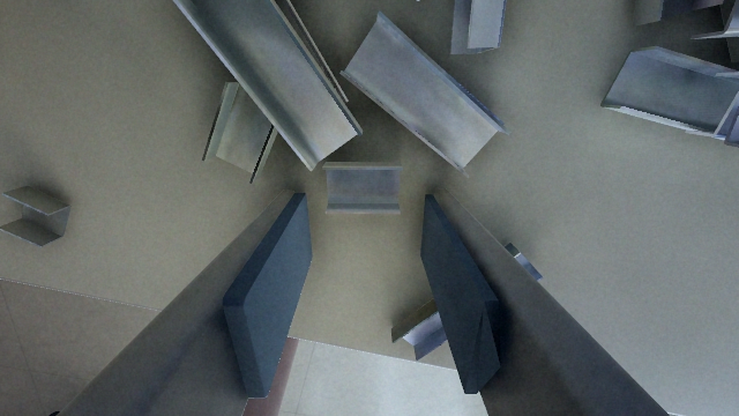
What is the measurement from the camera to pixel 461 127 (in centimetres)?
6.3

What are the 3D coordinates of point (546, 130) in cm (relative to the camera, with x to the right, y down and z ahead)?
(4.5, -2.0, 7.0)

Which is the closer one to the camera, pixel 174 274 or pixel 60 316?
pixel 174 274

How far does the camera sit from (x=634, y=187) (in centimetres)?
7.7

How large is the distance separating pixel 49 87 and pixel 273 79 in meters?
0.060

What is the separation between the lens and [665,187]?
0.077 m

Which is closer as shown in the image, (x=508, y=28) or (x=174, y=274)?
(x=508, y=28)

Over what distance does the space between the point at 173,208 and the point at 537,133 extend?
102 millimetres

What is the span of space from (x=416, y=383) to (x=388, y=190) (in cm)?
145.6

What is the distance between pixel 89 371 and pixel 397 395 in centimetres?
140.1

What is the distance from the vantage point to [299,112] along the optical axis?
5.5 cm

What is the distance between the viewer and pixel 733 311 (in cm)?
9.5

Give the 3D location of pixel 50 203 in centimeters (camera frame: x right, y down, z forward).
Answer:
(-8.7, -0.1, 7.5)

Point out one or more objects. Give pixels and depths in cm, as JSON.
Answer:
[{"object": "long metal channel", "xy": [310, 116], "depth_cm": 5.6}, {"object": "short metal channel", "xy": [358, 183], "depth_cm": 7.5}]

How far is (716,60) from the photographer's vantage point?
0.210 feet

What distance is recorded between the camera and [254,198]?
78mm

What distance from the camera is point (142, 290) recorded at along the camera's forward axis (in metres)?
0.092

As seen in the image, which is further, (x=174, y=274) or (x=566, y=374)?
(x=174, y=274)
